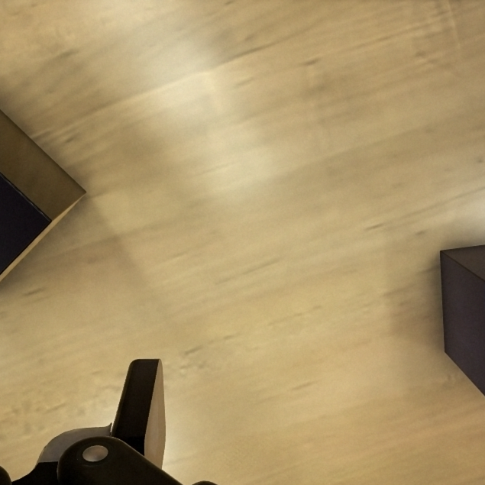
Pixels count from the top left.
Still short of pixel x=71, y=227 after the jaws advance 0.07 m straight ahead? Return a boolean.

True

What's the straight-line gap from fingertip to pixel x=216, y=308? In metres, please. No need to be exact.

About 0.14 m.

What is the two-direction offset between the gripper axis and pixel x=71, y=227? In metres, please. No need to be exact.

Left by 0.09 m; up by 0.01 m.

